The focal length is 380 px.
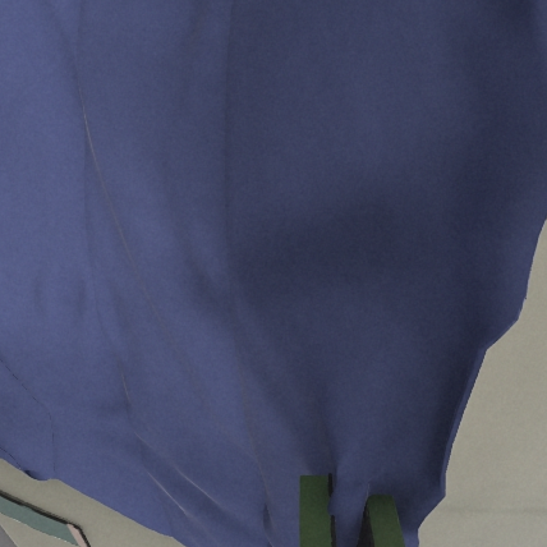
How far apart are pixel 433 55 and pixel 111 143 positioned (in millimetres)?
178

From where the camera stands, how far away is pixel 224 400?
0.639 feet

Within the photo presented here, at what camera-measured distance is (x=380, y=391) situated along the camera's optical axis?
8.5 centimetres

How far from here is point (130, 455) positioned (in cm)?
31.4

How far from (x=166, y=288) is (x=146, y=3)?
6.08 inches

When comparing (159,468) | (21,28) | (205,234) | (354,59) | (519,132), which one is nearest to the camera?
(519,132)

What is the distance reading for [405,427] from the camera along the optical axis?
80 mm

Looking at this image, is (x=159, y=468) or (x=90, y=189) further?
(x=159, y=468)

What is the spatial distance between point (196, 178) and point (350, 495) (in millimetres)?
131

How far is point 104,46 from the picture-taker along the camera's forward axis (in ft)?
0.570

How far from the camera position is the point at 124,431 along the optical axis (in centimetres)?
30.7

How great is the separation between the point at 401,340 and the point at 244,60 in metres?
0.104

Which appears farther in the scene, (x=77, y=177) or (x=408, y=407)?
(x=77, y=177)

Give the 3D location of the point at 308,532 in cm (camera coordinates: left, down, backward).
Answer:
(-0.6, 6.0, -7.2)

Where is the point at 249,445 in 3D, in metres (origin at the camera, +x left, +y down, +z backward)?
(0.015, 0.099, -0.201)

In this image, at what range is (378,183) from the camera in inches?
3.25

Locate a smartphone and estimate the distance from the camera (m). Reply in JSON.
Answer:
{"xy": [78, 537], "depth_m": 0.397}

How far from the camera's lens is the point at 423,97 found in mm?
66
